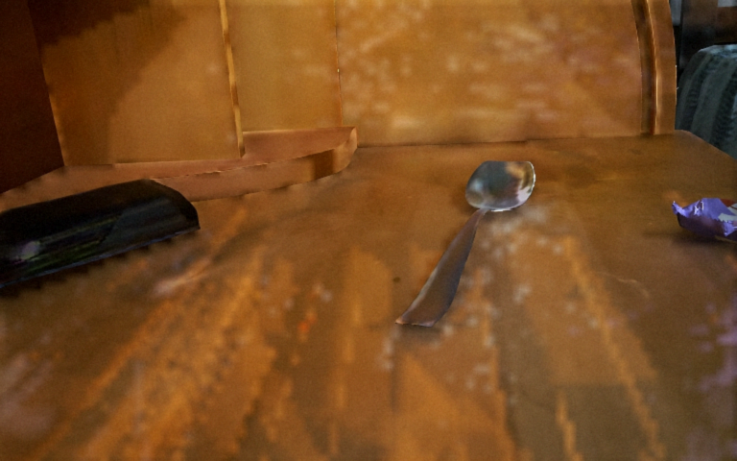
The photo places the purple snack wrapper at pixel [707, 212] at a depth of 316 mm.
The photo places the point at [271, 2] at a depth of 555 mm.
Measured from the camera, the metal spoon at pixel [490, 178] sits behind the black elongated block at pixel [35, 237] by 98 mm.
